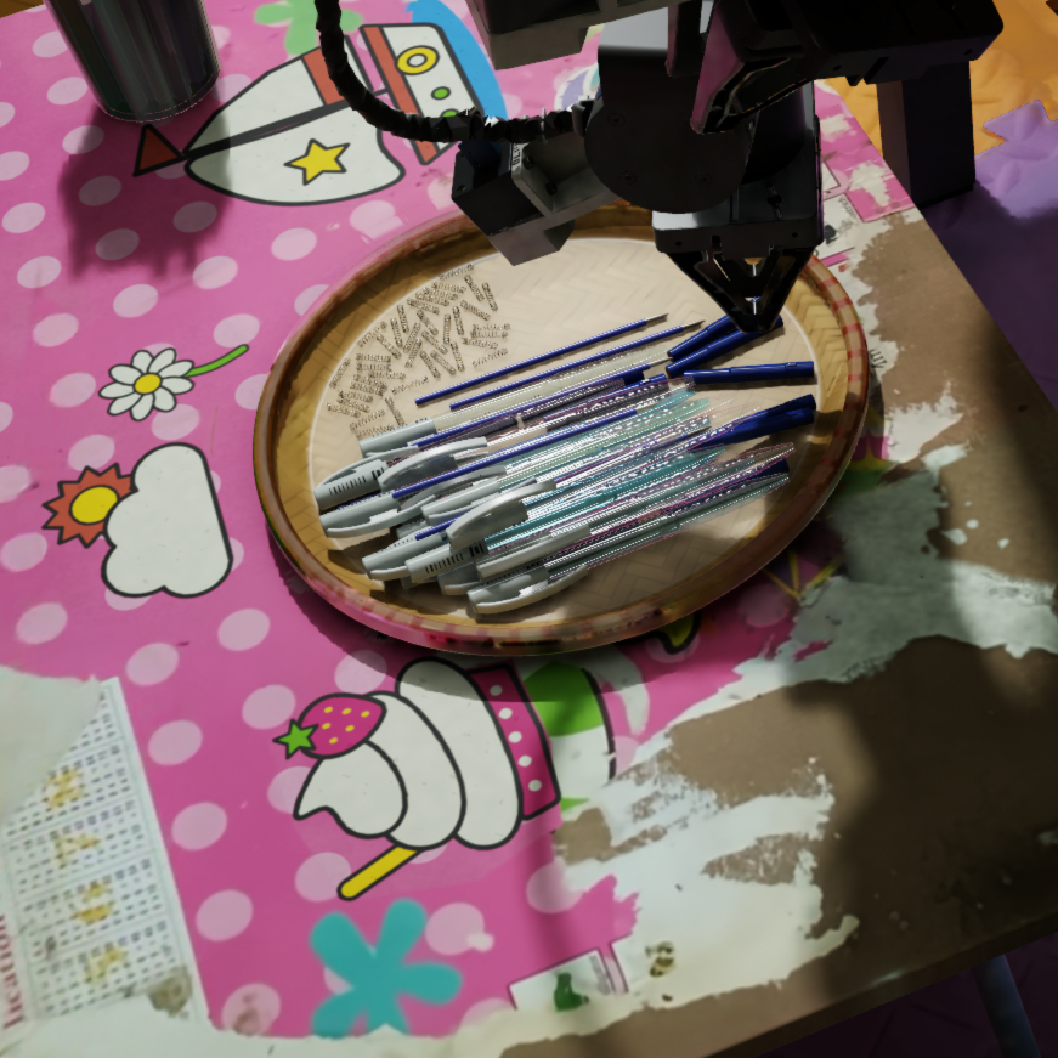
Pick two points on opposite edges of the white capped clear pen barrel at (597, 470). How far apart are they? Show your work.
Real span ≈ 14.3 cm
Endpoints: (447, 537), (759, 400)
Apparent span = √((759 - 447)² + (537 - 400)²) = 341 px
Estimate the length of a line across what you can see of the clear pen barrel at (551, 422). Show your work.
Real span ≈ 14.3 cm
Endpoints: (377, 480), (693, 376)
Apparent span = √((693 - 377)² + (480 - 376)²) = 333 px
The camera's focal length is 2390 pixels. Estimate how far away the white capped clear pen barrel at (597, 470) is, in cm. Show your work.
Depth = focal length · real span / apparent span = 2390 · 14.3 / 341 = 100.2 cm
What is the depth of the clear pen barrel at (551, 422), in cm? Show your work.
Depth = focal length · real span / apparent span = 2390 · 14.3 / 333 = 102.6 cm
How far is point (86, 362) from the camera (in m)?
1.12
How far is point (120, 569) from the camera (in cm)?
103.7
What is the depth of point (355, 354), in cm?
109.6
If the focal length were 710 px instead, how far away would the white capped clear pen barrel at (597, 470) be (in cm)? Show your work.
Depth = focal length · real span / apparent span = 710 · 14.3 / 341 = 29.8 cm
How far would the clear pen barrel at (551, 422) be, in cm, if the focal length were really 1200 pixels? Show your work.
Depth = focal length · real span / apparent span = 1200 · 14.3 / 333 = 51.5 cm
